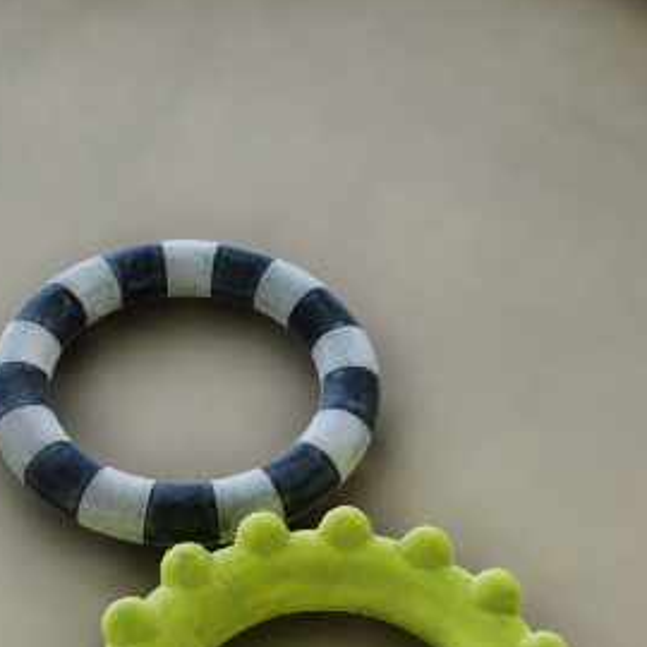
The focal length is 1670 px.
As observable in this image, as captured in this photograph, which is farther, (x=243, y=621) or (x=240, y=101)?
(x=240, y=101)

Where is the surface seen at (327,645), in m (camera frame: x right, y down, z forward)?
(0.000, 0.046, 0.235)

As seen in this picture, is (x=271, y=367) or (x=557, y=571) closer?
(x=557, y=571)

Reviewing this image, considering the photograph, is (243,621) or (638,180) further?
(638,180)

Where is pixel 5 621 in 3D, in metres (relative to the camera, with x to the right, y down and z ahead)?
(-0.044, 0.042, 0.235)

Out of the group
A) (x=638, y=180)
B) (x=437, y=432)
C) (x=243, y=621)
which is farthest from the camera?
(x=638, y=180)

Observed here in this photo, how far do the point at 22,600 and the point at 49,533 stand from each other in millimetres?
12

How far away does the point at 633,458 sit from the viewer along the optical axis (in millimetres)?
262

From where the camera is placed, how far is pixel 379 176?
1.002 ft

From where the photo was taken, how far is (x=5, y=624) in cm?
23.5

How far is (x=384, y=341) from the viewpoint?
0.908 feet

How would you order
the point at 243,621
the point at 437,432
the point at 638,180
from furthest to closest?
the point at 638,180 → the point at 437,432 → the point at 243,621

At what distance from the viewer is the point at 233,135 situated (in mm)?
311

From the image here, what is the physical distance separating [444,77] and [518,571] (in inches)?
4.62

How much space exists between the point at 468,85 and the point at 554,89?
0.056 ft

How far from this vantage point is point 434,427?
0.867ft

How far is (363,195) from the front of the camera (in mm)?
301

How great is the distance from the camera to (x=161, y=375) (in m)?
0.269

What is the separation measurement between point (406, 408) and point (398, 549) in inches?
1.46

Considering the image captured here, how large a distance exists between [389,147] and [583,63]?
0.162ft

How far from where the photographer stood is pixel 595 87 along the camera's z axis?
1.075ft

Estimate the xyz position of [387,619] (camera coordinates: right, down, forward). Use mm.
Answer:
(9, 42, 233)

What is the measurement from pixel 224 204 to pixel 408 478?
0.222 feet
